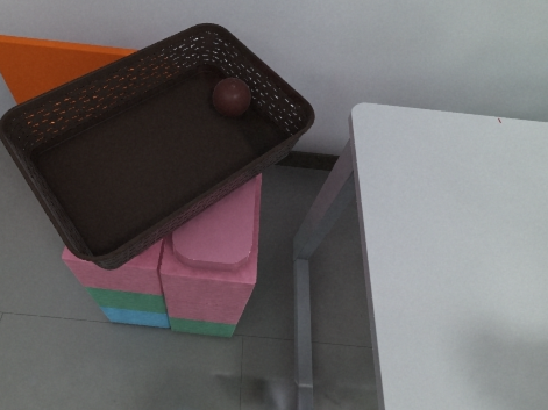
Query: Estimate the camera's range to the foam block at (x=225, y=249).
Result: 64 centimetres.
Query: Estimate the camera's range to the brown basket at (x=139, y=191).
Result: 65 centimetres.
Query: Estimate the camera's range to the reddish-brown sphere at (x=233, y=99).
Result: 71 centimetres.
Query: Estimate the camera's range to point (x=123, y=210).
Result: 63 centimetres.
Query: Estimate the camera's range to point (x=419, y=135).
Result: 73 centimetres.
Query: Estimate the camera's range to point (x=545, y=308).
Result: 62 centimetres.
Query: Need the closer of point (x=78, y=36) and point (x=522, y=351) to the camera.
Result: Point (x=522, y=351).
Query: Can you tell if point (x=285, y=148) is closer to the camera than point (x=54, y=214)?
Result: Nope.
